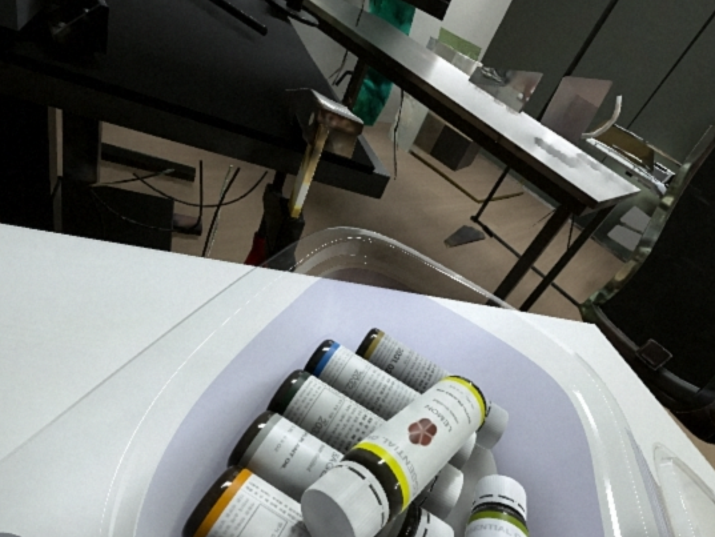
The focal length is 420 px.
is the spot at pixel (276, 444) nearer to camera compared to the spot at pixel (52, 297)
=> yep
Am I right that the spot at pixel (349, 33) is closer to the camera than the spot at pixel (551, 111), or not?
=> nope
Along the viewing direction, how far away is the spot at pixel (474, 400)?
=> 15 centimetres
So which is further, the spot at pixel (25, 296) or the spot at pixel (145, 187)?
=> the spot at pixel (145, 187)
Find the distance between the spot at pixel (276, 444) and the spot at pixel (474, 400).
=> 7 centimetres
